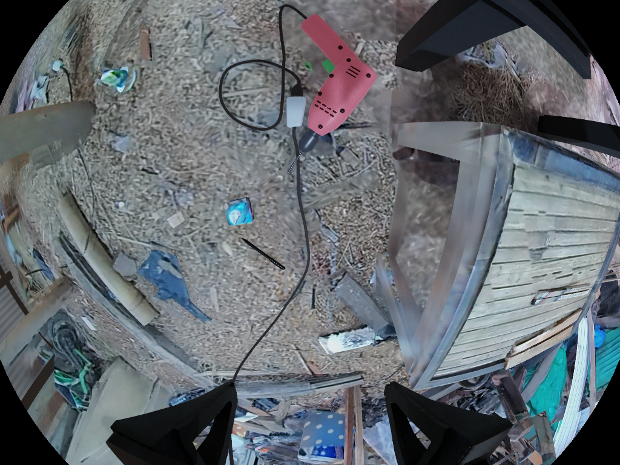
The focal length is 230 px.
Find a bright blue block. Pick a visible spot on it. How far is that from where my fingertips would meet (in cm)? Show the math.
Where the fingertips would meet: at (311, 394), depth ≈ 11.3 cm
Bright blue block: at (243, 209), depth ≈ 49.3 cm
Ahead = object depth − fingertip depth = 49.3 − 11.3 = 38.0 cm
Right of the fingertips ≈ -14.8 cm
Down from the fingertips ≈ -14.6 cm
Total distance = √(ahead² + right² + down²) = √(38.0² + (-14.8)² + (-14.6)²) = 43.3 cm
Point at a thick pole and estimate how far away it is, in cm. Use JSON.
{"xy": [143, 312], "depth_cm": 64.2}
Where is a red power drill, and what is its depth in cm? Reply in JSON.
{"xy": [345, 95], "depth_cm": 34.6}
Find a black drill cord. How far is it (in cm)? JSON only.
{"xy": [281, 35], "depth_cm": 34.2}
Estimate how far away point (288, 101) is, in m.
0.39
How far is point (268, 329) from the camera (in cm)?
57.6
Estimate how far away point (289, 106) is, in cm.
39.6
